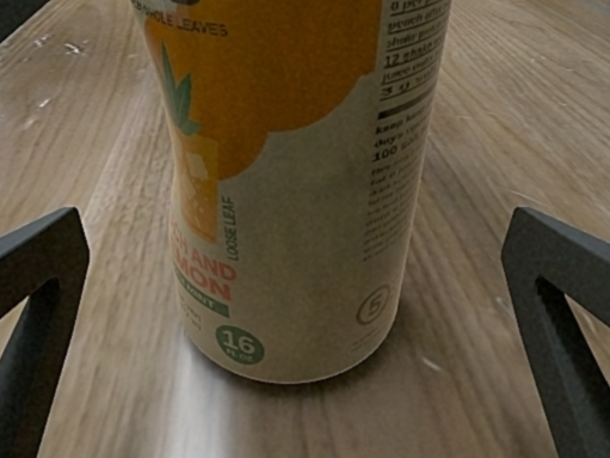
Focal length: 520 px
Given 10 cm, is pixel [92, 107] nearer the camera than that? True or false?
false

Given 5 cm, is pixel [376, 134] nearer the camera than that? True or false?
false

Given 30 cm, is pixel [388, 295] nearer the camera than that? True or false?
true

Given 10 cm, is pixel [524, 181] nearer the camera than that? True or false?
false

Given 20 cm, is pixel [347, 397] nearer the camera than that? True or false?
true

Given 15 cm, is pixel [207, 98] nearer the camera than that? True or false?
true

